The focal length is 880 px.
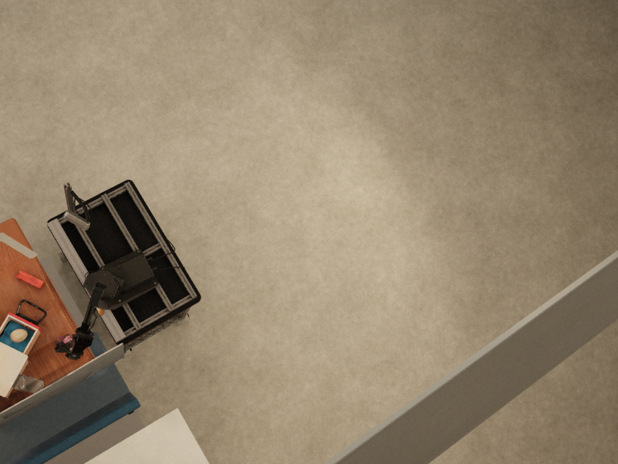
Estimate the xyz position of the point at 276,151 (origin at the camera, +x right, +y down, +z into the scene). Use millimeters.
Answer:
(-154, -382, 4165)

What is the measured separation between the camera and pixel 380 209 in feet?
13.81

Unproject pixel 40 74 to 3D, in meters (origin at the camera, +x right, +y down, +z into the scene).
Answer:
(-1.215, -0.714, 4.011)

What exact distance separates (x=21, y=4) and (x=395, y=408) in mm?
2522

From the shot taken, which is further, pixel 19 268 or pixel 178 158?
pixel 178 158

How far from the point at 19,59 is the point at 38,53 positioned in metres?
0.09

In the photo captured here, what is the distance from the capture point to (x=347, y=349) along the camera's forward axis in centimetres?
401.2

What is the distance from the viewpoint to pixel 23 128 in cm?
393.6

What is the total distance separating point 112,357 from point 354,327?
1.27 meters

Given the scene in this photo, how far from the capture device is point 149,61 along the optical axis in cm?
413.5

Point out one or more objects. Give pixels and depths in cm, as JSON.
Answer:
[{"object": "drawer", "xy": [22, 318], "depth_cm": 301.3}]

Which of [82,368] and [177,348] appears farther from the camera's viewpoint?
[177,348]

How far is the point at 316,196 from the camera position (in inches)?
163.55

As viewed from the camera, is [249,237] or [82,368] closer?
[82,368]

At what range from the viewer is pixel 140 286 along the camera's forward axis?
10.425 ft

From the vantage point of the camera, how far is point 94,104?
4.03m

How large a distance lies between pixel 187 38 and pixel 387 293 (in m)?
1.54

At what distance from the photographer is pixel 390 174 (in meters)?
4.26
